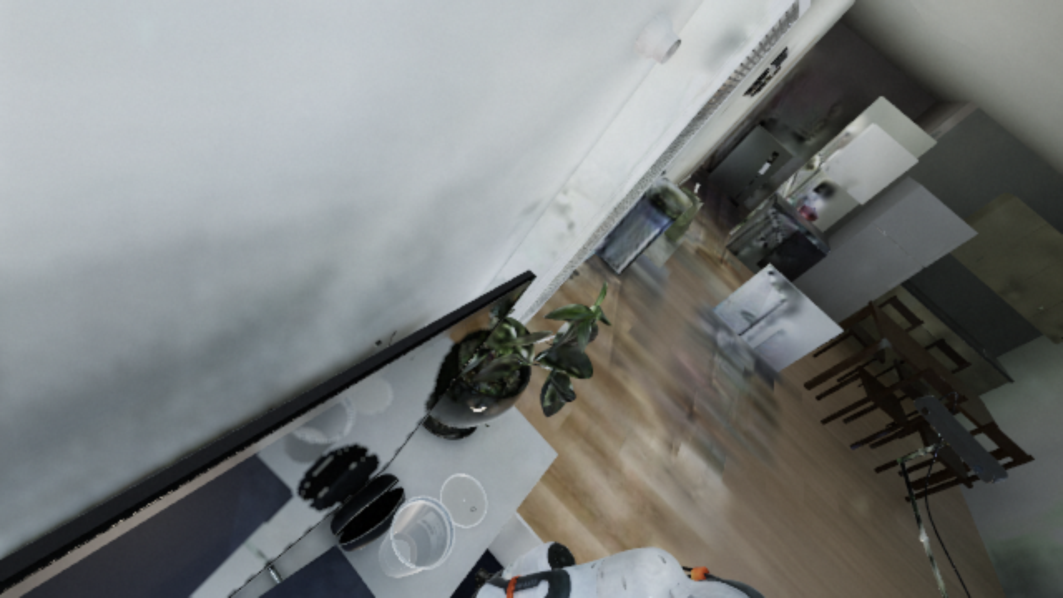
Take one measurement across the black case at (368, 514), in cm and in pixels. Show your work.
Actual span ≈ 14.3 cm
Endpoints: (338, 544), (395, 488)
Apparent span = √((395 - 338)² + (544 - 488)²) = 80 px
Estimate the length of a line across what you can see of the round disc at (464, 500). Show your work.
Actual span ≈ 11.2 cm
Endpoints: (451, 477), (478, 523)
Apparent span = √((478 - 451)² + (523 - 477)²) = 53 px
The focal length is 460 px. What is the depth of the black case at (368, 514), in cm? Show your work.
Depth = focal length · actual span / apparent span = 460 · 14.3 / 80 = 82.2 cm
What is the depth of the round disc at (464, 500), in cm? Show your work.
Depth = focal length · actual span / apparent span = 460 · 11.2 / 53 = 97.2 cm
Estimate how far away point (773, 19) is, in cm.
102.5
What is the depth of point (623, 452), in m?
2.276
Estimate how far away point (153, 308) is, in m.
0.478
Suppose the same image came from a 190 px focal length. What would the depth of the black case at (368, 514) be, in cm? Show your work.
Depth = focal length · actual span / apparent span = 190 · 14.3 / 80 = 34.0 cm
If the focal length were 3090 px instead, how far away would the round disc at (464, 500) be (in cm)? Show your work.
Depth = focal length · actual span / apparent span = 3090 · 11.2 / 53 = 653.0 cm
